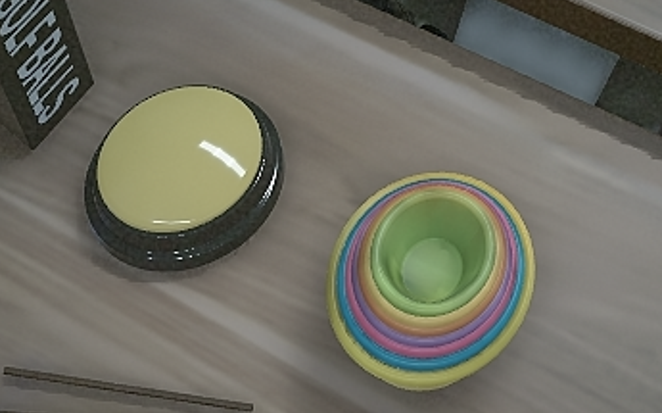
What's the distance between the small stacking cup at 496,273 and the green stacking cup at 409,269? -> 40 mm
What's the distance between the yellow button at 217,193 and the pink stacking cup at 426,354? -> 128 mm
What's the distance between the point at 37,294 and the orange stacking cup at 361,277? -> 160 mm
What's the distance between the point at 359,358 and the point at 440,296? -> 43 mm
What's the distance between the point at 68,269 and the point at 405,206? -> 166 mm
